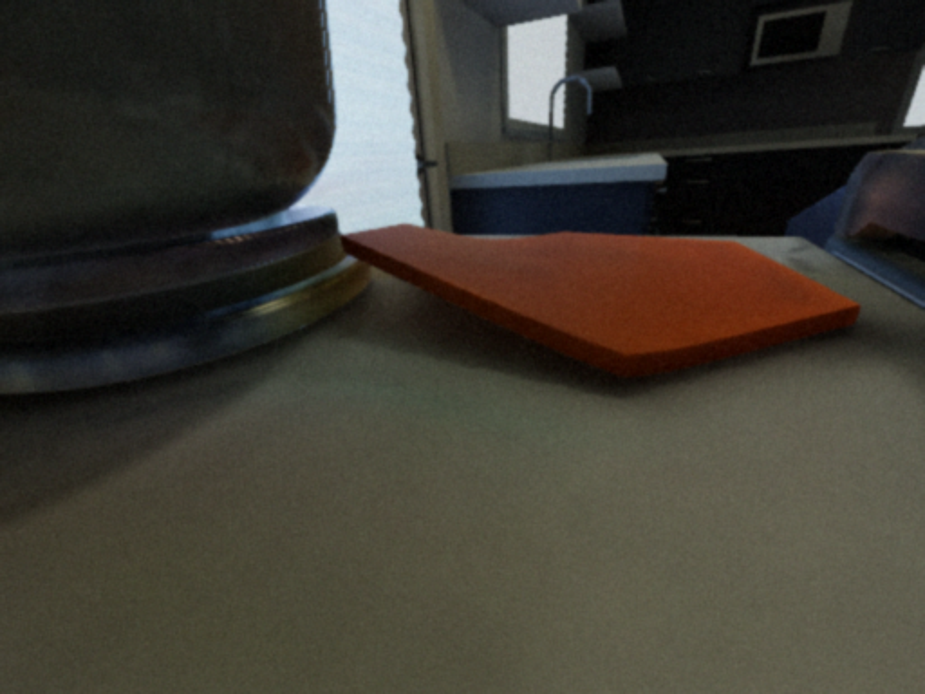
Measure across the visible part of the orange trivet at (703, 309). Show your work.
Real size ≈ 12.4 cm
Endpoints: (435, 295), (856, 318)
Size in the image = √((856 − 435)² + (318 − 295)²) = 422 px
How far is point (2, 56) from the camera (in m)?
0.070
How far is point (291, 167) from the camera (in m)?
0.125
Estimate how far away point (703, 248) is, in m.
0.196
